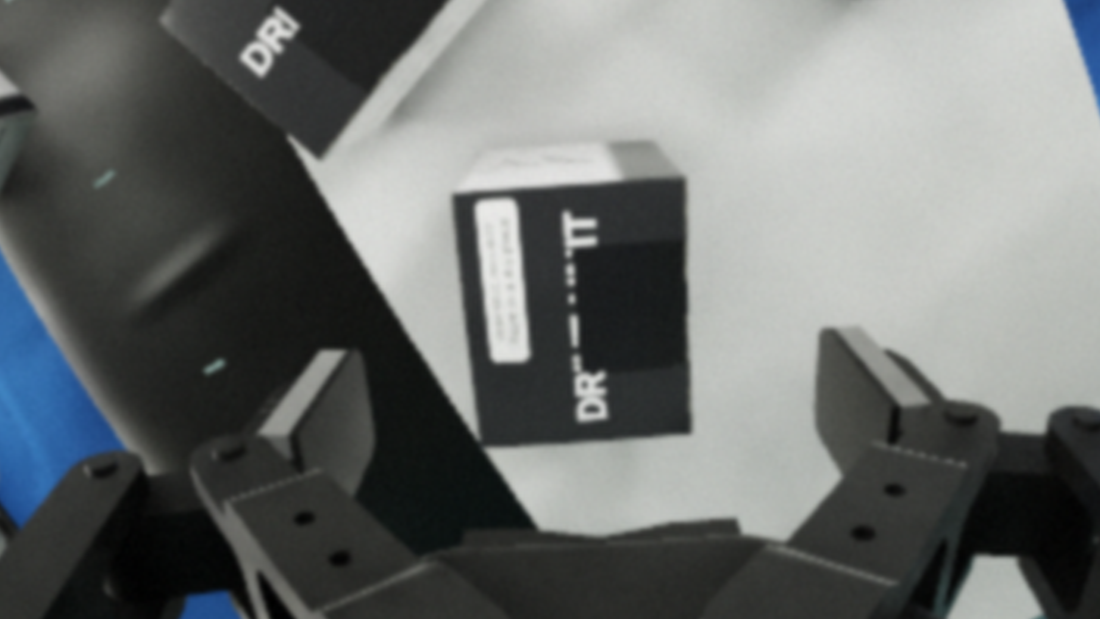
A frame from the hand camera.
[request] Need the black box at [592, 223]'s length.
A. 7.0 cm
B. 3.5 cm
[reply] A.
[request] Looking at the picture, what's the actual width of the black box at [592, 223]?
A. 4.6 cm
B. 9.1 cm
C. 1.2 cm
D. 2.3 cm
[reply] A.
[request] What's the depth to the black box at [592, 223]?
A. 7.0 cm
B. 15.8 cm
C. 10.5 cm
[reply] B.
